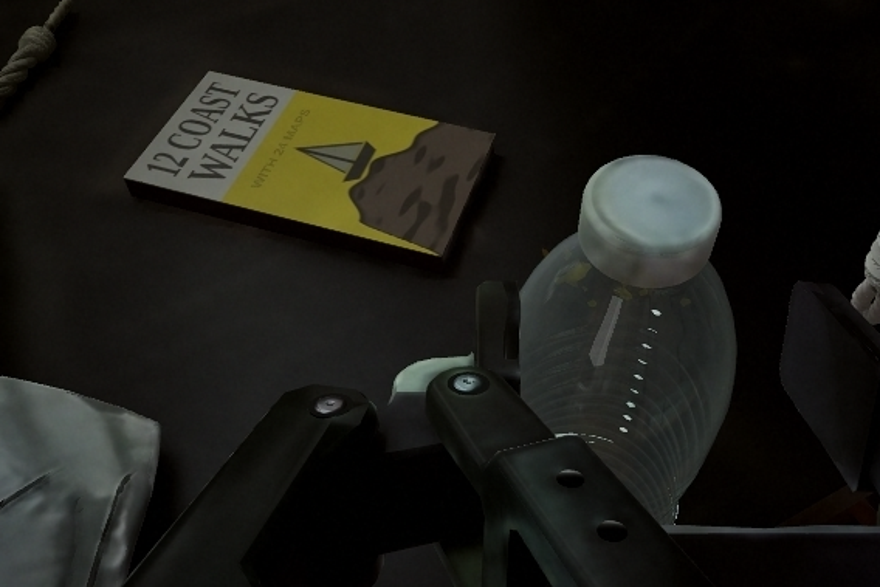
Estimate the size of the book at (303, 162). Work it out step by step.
Real size ≈ 17.6 cm
Opposite edges: (162, 127), (472, 205)
Size in pixels = √((472 − 162)² + (205 − 127)²) = 320 px
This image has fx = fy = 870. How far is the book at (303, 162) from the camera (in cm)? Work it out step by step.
Distance = focal length × real size ÷ size in pixels = 870 × 17.6 ÷ 320 = 47.9 cm
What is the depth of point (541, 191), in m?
0.46
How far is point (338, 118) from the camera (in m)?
0.48
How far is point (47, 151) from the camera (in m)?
0.48
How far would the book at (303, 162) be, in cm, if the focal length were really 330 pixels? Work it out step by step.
Distance = focal length × real size ÷ size in pixels = 330 × 17.6 ÷ 320 = 18.2 cm
